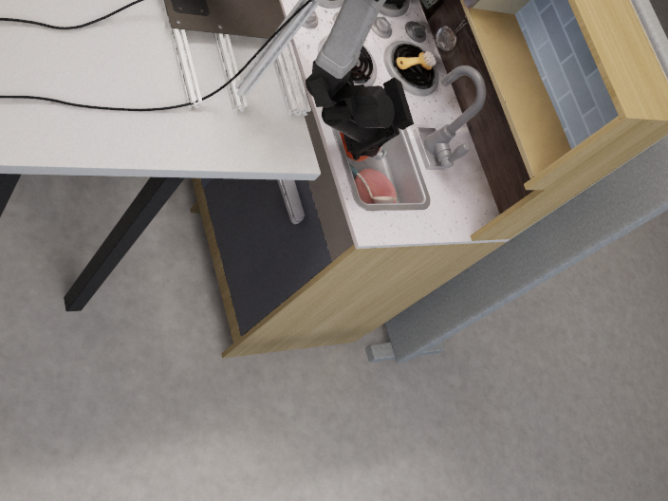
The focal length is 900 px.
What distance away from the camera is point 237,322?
6.614 ft

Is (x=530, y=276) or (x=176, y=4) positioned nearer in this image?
(x=176, y=4)

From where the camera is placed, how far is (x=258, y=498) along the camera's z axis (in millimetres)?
1978

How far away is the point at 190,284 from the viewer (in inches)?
83.69

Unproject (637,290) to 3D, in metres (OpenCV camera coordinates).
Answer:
(1.006, 0.134, 3.002)

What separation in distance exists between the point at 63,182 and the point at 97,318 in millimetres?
338

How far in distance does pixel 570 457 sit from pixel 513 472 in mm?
225

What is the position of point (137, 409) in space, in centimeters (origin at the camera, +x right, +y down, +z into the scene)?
(-42.2, 34.0, 192.3)

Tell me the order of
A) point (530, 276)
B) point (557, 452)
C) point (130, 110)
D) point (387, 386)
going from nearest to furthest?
point (130, 110) → point (530, 276) → point (387, 386) → point (557, 452)

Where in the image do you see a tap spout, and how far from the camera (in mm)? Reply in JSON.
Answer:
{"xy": [479, 89], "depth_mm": 1696}

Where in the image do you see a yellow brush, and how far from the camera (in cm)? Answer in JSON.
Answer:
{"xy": [429, 59], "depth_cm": 189.6}

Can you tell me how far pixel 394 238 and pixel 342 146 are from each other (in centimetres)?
20.2

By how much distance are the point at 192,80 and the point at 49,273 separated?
0.68 metres

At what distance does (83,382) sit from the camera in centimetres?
188.7

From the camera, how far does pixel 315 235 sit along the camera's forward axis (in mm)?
1747

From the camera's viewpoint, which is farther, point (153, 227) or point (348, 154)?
point (153, 227)

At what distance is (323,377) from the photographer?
7.237 ft

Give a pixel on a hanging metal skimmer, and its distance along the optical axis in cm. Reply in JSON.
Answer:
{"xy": [449, 43], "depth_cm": 195.5}

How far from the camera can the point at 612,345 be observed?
2816 millimetres

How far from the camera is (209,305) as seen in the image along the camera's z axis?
83.77 inches
